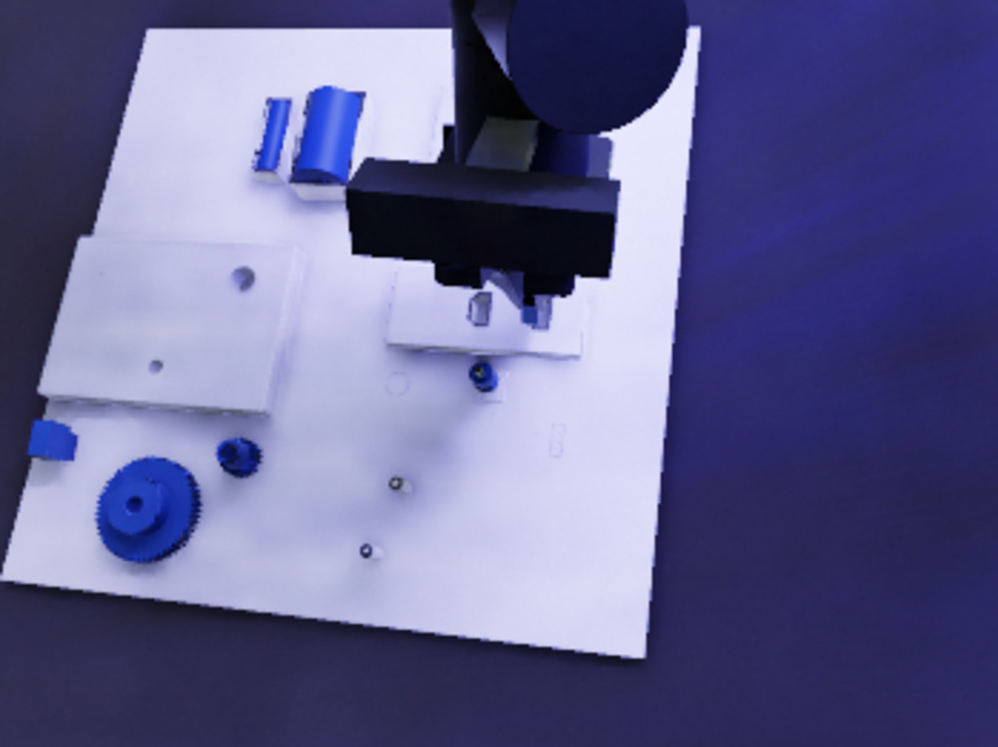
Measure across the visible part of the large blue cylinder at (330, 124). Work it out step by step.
Physical size ≈ 5.8 cm
Endpoints: (319, 180), (338, 89)
Size in the image = √((338 − 319)² + (180 − 89)²) = 93 px
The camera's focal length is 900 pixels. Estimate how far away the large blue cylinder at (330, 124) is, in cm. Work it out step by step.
Depth = focal length × physical size / size in the image = 900 × 5.8 / 93 = 56.1 cm
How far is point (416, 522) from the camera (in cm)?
50.8
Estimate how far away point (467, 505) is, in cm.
50.6
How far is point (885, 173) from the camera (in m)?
0.527
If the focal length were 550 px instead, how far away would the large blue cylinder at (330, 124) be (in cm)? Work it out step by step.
Depth = focal length × physical size / size in the image = 550 × 5.8 / 93 = 34.3 cm
